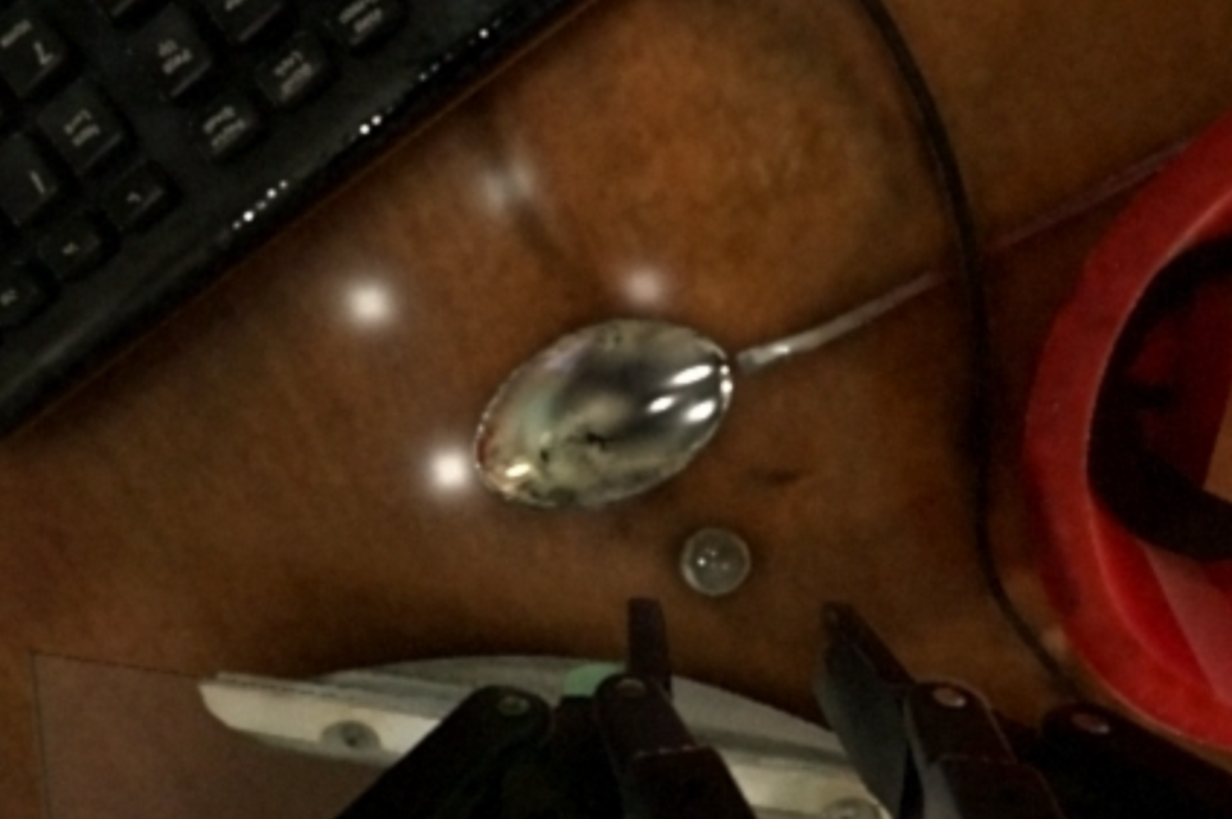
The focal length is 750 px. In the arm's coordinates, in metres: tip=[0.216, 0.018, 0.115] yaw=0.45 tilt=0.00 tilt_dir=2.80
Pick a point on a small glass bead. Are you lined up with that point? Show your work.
Small glass bead: at (716, 570)
Where the gripper would land: (710, 577)
Offset right in the image ≈ 0.002 m
Offset up in the image ≈ 0.001 m
Image right, in the arm's axes = (cos(yaw), sin(yaw)) = (cos(0.45), sin(0.45)) = (0.900, 0.435)
Image up, in the arm's axes = (-sin(yaw), cos(yaw)) = (-0.435, 0.900)
Move = offset right × image right + offset up × image up = 0.002 × (0.900, 0.435) + 0.001 × (-0.435, 0.900) = (0.001, 0.002) m
Target = tip + move = (0.216, 0.018) + (0.001, 0.002) = (0.217, 0.020) m
Distance to move = √(0.001² + 0.002²) = 0.002 m
Lined up (within 0.02 m)? 0.002 < 0.02, so yes
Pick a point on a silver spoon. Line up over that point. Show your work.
Silver spoon: at (605, 419)
Where the gripper would land: (710, 577)
Offset right in the image ≈ -0.029 m
Offset up in the image ≈ 0.041 m
Image right, in the arm's axes = (cos(yaw), sin(yaw)) = (cos(0.45), sin(0.45)) = (0.900, 0.435)
Image up, in the arm's axes = (-sin(yaw), cos(yaw)) = (-0.435, 0.900)
Move = offset right × image right + offset up × image up = -0.029 × (0.900, 0.435) + 0.041 × (-0.435, 0.900) = (-0.044, 0.024) m
Target = tip + move = (0.216, 0.018) + (-0.044, 0.024) = (0.172, 0.042) m
Distance to move = √((-0.044)² + 0.024²) = 0.050 m
Already lined up (within 0.02 m)? 0.050 ≥ 0.02, so no
